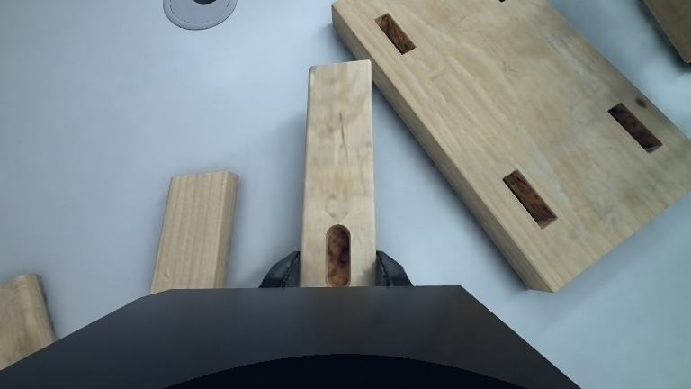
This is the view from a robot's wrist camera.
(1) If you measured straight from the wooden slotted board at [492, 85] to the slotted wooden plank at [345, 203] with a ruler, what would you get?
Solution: Around 0.134 metres.
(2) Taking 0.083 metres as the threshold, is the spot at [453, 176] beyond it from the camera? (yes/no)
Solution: Yes.
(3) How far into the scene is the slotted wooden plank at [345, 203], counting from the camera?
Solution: Around 0.123 metres.
